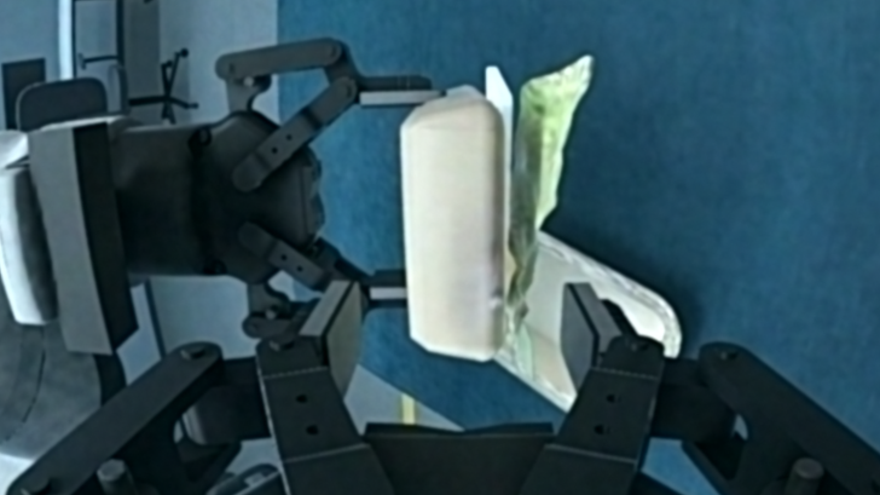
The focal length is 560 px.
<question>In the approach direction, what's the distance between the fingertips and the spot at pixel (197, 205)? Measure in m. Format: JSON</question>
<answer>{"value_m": 0.09}</answer>
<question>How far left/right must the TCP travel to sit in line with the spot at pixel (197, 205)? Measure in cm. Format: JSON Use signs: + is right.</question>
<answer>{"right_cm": -12}</answer>
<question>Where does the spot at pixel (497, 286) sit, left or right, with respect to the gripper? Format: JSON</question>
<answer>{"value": "right"}</answer>
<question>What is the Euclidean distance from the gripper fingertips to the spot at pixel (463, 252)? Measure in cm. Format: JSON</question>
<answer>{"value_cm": 3}</answer>
